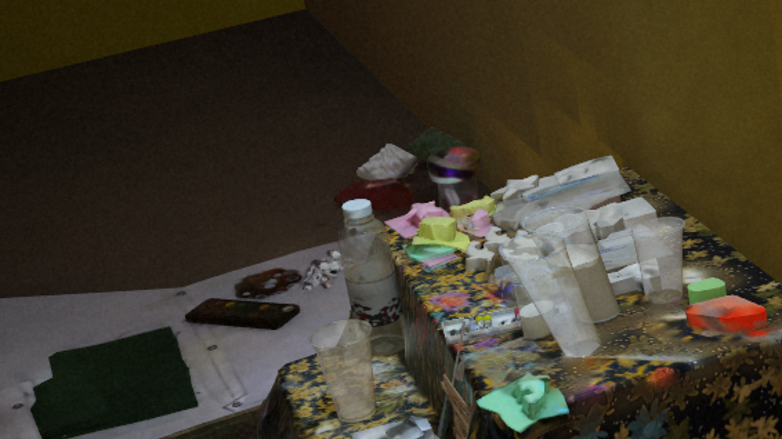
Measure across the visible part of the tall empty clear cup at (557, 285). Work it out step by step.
Physical size ≈ 16.5 cm
Edges: (524, 234), (599, 351)
Size in the image = √((599 − 524)² + (351 − 234)²) = 139 px
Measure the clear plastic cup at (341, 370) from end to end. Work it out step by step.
Physical size ≈ 13.1 cm
Edges: (339, 320), (344, 421)
Size in the image = √((344 − 339)² + (421 − 320)²) = 101 px
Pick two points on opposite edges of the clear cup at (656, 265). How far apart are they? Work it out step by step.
Physical size ≈ 10.6 cm
Edges: (656, 218), (656, 303)
Size in the image = 303 − 218 = 85 px
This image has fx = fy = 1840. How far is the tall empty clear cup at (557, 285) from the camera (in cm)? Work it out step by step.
Depth = focal length × physical size ÷ size in the image = 1840 × 16.5 ÷ 139 = 218.4 cm
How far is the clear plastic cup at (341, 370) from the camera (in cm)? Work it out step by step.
Depth = focal length × physical size ÷ size in the image = 1840 × 13.1 ÷ 101 = 238.7 cm
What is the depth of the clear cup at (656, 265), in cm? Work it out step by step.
Depth = focal length × physical size ÷ size in the image = 1840 × 10.6 ÷ 85 = 229.5 cm
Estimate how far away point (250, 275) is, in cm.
341.5
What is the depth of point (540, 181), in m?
2.691
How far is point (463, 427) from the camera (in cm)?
221.4
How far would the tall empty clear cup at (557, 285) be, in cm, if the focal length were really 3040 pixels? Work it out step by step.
Depth = focal length × physical size ÷ size in the image = 3040 × 16.5 ÷ 139 = 360.9 cm
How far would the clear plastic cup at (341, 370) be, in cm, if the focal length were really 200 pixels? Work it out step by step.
Depth = focal length × physical size ÷ size in the image = 200 × 13.1 ÷ 101 = 25.9 cm
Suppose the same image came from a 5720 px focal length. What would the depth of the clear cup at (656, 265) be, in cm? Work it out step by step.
Depth = focal length × physical size ÷ size in the image = 5720 × 10.6 ÷ 85 = 713.3 cm
